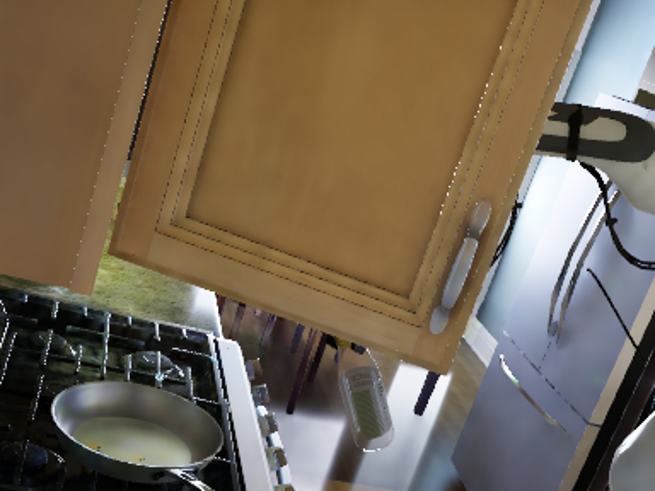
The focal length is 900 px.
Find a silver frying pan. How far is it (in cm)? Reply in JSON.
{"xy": [120, 418], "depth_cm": 150.9}
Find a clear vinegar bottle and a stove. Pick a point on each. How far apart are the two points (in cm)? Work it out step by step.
Clear vinegar bottle: at (367, 403), depth ~ 111.9 cm
Stove: at (212, 350), depth ~ 192.6 cm
Difference across the image ~ 39.7 cm
Depth difference = 192.6 - 111.9 = 80.7 cm
Straight-line distance = sqrt(difference across the image**2 + depth difference**2) = sqrt(39.7**2 + 80.7**2) = 89.9 cm
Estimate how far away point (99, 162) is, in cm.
75.1
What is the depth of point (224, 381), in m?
1.830
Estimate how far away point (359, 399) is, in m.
1.115
